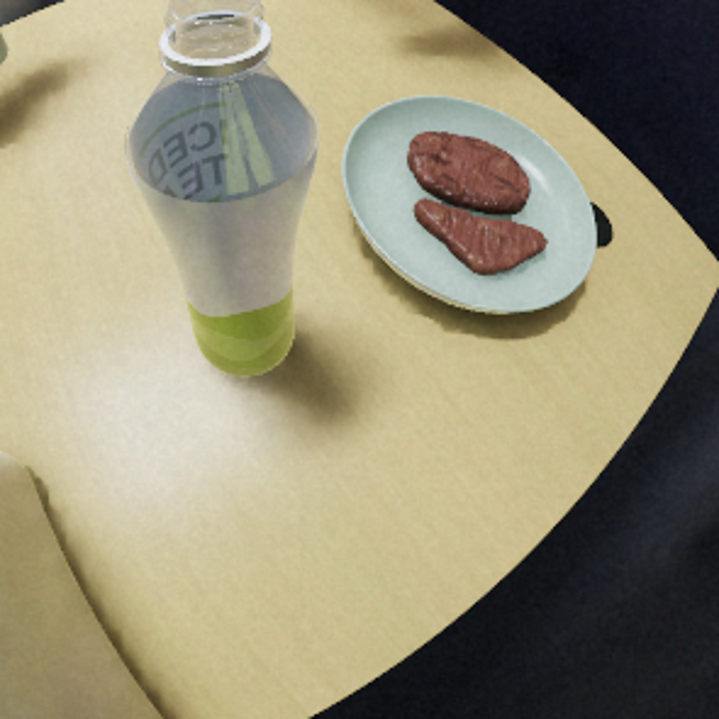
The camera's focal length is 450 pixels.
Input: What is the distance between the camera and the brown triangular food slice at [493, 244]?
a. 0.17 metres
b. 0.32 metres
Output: b. 0.32 metres
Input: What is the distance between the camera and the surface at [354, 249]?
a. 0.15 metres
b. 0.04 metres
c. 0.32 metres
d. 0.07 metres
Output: c. 0.32 metres
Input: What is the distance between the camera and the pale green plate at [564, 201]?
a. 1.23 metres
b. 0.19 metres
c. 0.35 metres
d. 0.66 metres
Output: c. 0.35 metres
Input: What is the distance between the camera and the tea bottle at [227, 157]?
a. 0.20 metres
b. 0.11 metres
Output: b. 0.11 metres
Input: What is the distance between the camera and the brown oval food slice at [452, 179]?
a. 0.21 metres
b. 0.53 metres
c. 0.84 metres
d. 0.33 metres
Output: d. 0.33 metres
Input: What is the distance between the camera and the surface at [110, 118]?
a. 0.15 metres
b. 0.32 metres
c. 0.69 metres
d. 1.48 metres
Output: b. 0.32 metres
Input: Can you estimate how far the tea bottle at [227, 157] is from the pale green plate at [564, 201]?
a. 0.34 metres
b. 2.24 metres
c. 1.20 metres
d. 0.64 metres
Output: a. 0.34 metres
